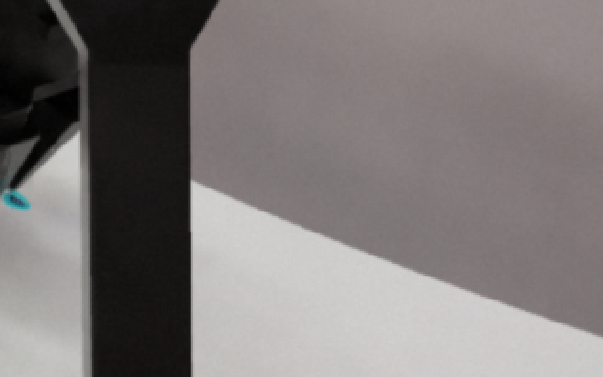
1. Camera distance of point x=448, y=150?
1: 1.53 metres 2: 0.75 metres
1
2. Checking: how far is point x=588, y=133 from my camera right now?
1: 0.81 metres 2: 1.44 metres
2
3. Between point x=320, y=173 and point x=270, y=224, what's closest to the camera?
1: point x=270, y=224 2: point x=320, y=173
1
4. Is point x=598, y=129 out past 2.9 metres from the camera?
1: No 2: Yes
1
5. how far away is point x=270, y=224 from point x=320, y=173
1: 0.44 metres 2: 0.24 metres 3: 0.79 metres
1
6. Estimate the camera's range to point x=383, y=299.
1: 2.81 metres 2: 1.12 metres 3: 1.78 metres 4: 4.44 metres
2
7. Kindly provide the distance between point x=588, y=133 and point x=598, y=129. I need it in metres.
0.01 metres
